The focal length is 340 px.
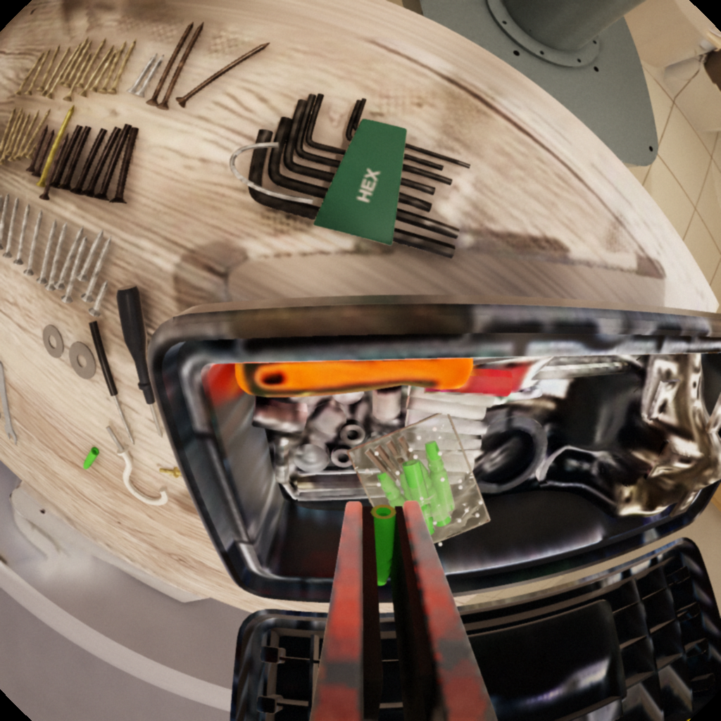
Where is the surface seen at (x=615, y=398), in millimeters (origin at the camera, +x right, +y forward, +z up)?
(108, 113, -16)

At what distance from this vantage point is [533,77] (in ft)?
1.280

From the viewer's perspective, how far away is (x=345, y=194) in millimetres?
115

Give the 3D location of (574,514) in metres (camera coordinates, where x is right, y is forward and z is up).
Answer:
(0.103, 0.127, -0.074)

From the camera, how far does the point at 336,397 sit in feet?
0.424

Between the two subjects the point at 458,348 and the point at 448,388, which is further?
the point at 448,388

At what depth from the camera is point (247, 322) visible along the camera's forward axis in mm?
68

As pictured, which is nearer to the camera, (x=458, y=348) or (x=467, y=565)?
(x=458, y=348)

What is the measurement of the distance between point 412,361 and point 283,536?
9.6 centimetres

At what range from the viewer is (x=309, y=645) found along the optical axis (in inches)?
4.66

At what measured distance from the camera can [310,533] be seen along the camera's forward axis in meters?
0.132

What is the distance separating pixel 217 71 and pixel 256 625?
0.245 metres

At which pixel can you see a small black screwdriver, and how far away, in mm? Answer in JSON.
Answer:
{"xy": [92, 329], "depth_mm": 141}

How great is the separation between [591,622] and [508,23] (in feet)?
2.553

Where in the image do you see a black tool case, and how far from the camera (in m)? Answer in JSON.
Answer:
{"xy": [258, 512], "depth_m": 0.113}

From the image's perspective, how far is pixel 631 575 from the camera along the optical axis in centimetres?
11.2

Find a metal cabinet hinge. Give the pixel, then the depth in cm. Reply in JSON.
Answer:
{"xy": [675, 469], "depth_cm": 9.5}

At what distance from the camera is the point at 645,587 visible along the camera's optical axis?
0.372 ft

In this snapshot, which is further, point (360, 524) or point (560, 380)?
point (560, 380)

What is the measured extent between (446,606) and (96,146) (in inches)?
8.56
